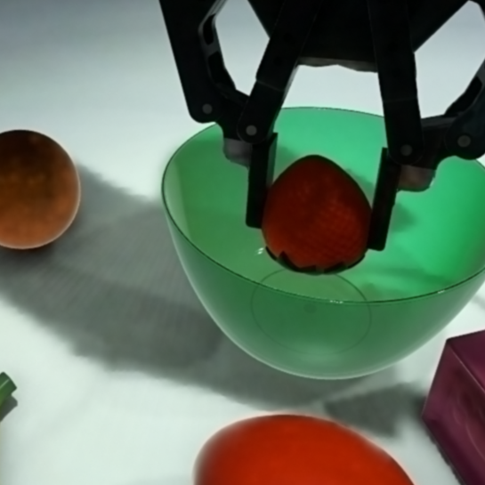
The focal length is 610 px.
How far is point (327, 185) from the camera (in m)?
0.238
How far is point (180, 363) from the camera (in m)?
0.299
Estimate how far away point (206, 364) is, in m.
0.298
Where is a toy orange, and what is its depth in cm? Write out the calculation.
Pixel: (26, 200)
Opposite edges: (19, 130), (19, 248)
Size in pixels = 248 - 130 = 118 px
Physical size ≈ 6.8 cm
Depth = focal length * physical size / size in pixels = 610 * 6.8 / 118 = 35.2 cm
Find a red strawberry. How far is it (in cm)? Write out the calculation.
Pixel: (305, 231)
Opposite edges: (311, 275), (322, 156)
Size in pixels = sqrt((322 - 311)^2 + (275 - 156)^2) = 120 px
Physical size ≈ 4.8 cm
Depth = focal length * physical size / size in pixels = 610 * 4.8 / 120 = 24.4 cm
